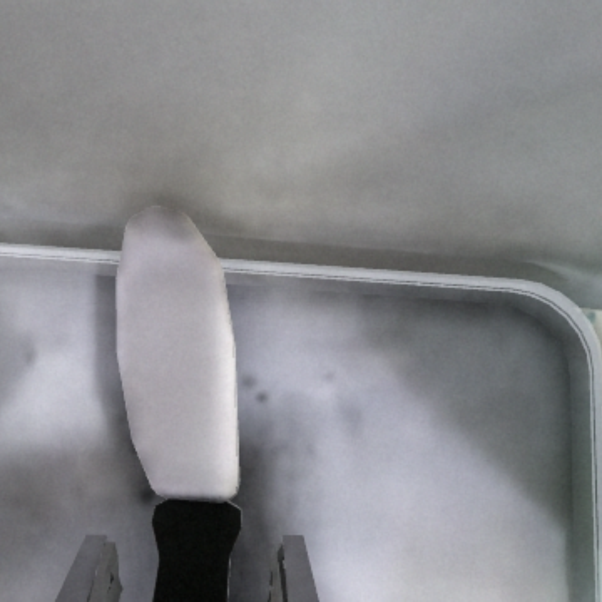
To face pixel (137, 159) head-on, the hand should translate 1.2 centimeters to the left and 8.2 centimeters up.
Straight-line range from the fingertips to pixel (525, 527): 8.0 centimeters.
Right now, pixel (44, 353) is 6.7 centimeters from the gripper tips.
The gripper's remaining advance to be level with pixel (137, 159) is 2.8 centimeters.
